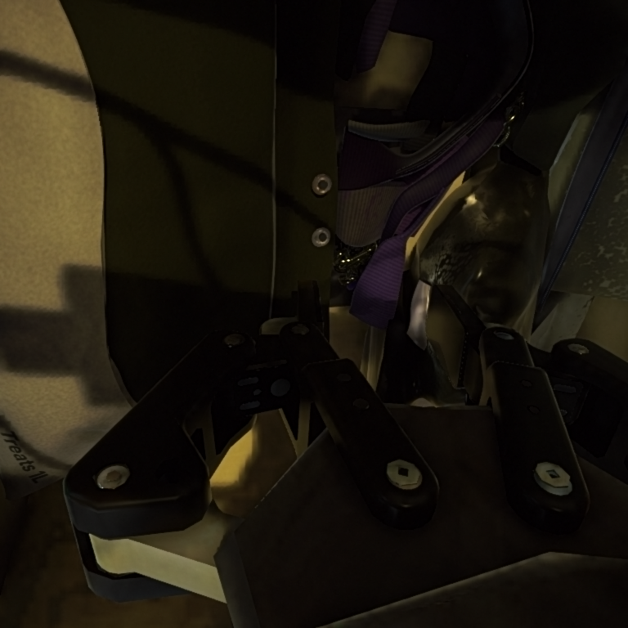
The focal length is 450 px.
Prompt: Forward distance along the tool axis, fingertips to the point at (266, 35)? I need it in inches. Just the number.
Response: 0.3

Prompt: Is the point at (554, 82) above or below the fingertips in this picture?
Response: above

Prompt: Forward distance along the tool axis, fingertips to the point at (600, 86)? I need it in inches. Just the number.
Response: 1.9

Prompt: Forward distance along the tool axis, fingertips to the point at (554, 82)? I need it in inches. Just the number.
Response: 2.2

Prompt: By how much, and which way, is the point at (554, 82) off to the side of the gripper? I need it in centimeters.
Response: 8.2 to the right

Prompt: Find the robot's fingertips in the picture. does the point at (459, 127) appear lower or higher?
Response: higher

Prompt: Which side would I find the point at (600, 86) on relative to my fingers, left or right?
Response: right

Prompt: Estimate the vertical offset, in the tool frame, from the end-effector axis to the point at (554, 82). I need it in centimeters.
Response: 7.6 up

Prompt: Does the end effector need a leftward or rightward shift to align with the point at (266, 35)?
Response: left

